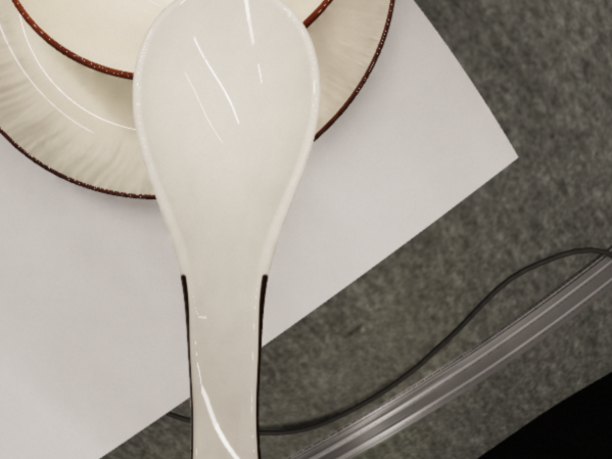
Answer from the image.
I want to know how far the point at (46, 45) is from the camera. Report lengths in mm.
189 mm.
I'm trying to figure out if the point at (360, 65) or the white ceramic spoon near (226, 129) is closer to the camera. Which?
The white ceramic spoon near (226, 129).
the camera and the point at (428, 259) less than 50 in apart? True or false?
True.
